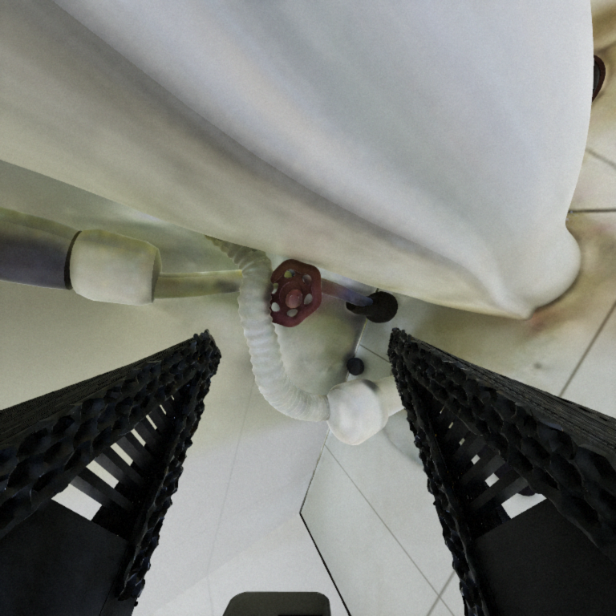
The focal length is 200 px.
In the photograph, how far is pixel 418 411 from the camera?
0.233ft

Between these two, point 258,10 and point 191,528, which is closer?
point 258,10

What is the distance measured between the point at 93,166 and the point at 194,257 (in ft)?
0.602

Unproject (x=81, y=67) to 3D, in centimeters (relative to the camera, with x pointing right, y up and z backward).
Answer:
(-3.1, 3.3, -2.7)

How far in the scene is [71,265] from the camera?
0.119 meters

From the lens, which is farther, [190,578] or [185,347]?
[190,578]

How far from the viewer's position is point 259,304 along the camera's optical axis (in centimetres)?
16.2

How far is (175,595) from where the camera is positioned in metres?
0.399

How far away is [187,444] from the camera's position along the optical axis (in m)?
0.072

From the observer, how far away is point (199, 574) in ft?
1.381

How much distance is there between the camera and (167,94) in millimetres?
30

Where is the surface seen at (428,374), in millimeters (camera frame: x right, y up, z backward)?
(39, -22, -65)

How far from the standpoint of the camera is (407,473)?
0.373 metres

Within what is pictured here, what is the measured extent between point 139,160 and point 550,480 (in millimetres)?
107

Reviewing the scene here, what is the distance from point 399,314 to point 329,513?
54.0 centimetres

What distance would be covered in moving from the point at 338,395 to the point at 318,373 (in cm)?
21.1

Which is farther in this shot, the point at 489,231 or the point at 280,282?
the point at 280,282
